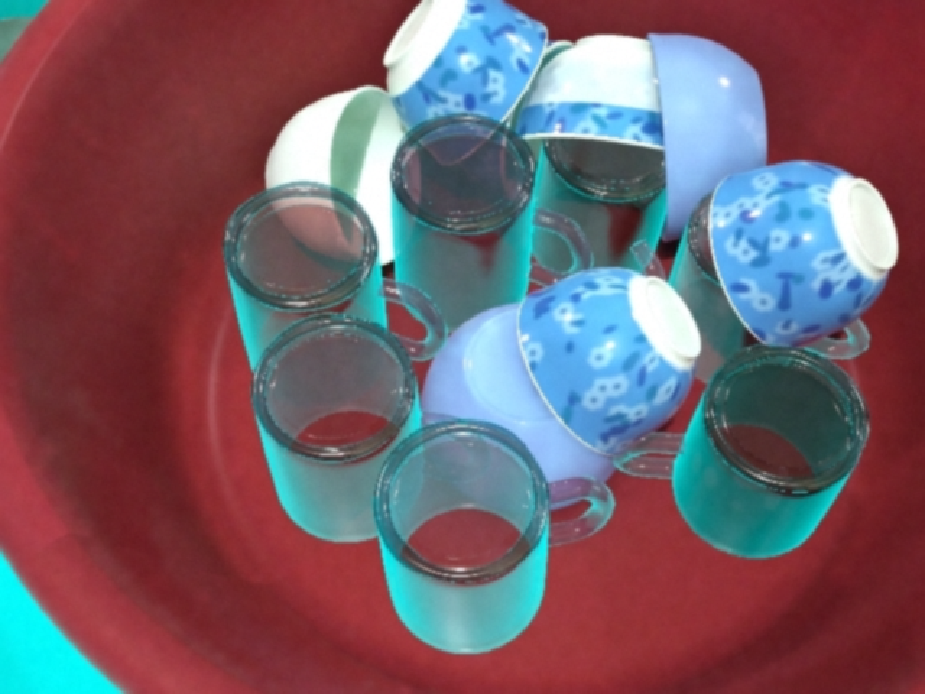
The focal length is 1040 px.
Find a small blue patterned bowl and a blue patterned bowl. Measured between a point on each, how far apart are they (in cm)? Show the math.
Small blue patterned bowl: pixel (801, 223), depth ≈ 40.0 cm
Blue patterned bowl: pixel (604, 375), depth ≈ 40.6 cm
Difference across the image ≈ 9.5 cm
Depth difference = 40.6 - 40.0 = 0.6 cm
Distance = √(difference across the image² + depth difference²) = √(9.5² + 0.6²) = 9.5 cm
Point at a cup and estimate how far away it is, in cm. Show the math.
Pixel: (795, 446)
Edge pixels: (702, 396), (832, 503)
Apparent size = √((832 - 702)² + (503 - 396)²) = 168 px
Physical size ≈ 6.6 cm
Distance from the camera = focal length · physical size / apparent size = 1040 · 6.6 / 168 = 40.9 cm
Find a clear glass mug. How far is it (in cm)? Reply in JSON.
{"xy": [448, 571], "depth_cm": 34.6}
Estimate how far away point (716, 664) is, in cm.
41.0
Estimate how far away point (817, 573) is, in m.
0.429
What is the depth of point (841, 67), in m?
0.462
